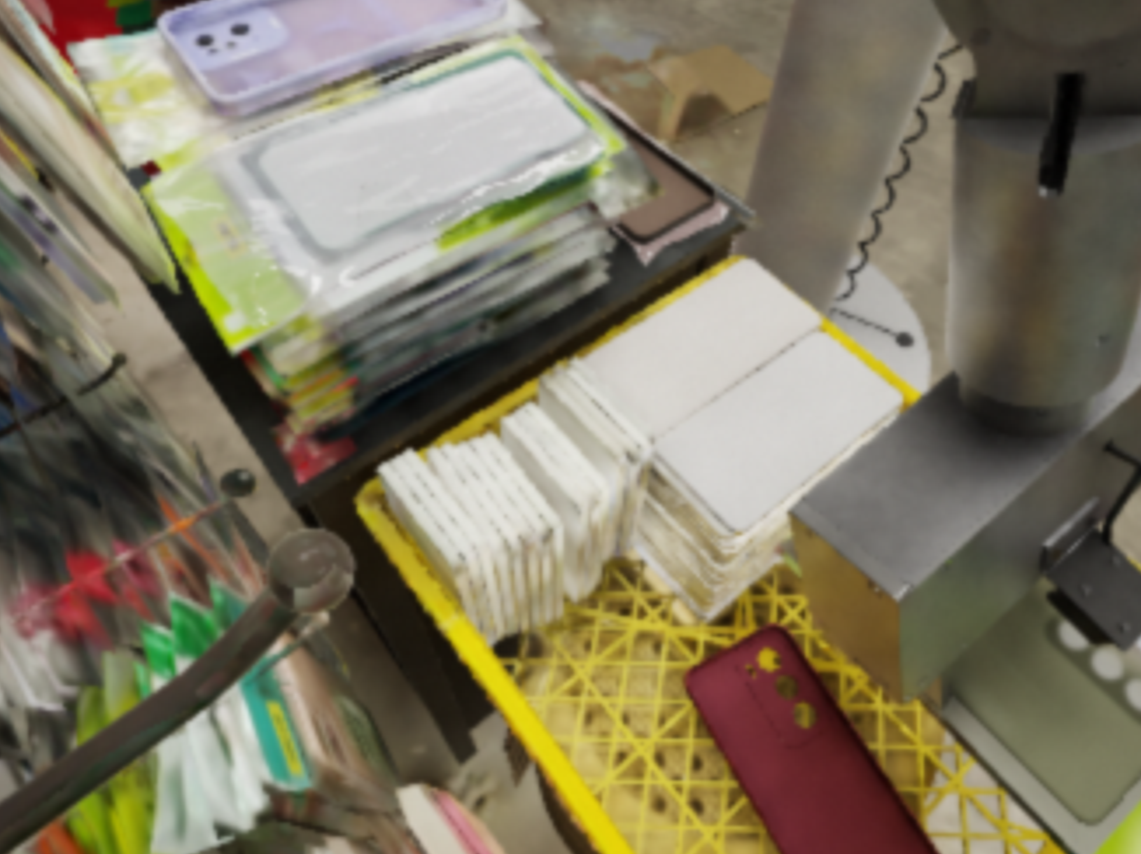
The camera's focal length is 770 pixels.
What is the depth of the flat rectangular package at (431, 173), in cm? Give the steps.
Actual span: about 19.9 cm
Endpoints: (196, 254), (580, 122)
Apparent span = sqrt((580 - 196)^2 + (254 - 122)^2) = 406 px
Depth = focal length * actual span / apparent span = 770 * 19.9 / 406 = 37.7 cm
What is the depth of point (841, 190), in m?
0.89
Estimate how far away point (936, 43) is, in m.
0.77
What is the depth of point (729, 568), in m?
0.46
